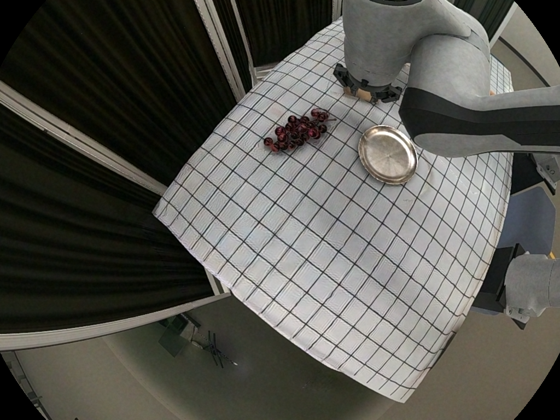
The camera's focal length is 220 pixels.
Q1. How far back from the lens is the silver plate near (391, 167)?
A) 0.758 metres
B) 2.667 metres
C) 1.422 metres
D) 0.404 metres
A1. D

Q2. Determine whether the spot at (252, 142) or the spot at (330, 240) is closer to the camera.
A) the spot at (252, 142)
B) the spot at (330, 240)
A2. B

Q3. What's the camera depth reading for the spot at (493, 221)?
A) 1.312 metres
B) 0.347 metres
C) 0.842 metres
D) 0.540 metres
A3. B

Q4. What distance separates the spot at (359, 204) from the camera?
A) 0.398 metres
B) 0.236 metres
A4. A

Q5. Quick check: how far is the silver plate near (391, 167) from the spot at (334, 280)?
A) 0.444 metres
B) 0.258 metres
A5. B

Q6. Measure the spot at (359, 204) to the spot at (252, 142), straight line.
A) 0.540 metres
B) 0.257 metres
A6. B

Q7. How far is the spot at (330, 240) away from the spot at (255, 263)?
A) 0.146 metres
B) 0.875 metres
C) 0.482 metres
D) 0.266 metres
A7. A

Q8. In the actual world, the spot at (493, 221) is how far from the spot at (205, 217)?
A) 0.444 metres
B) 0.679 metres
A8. B

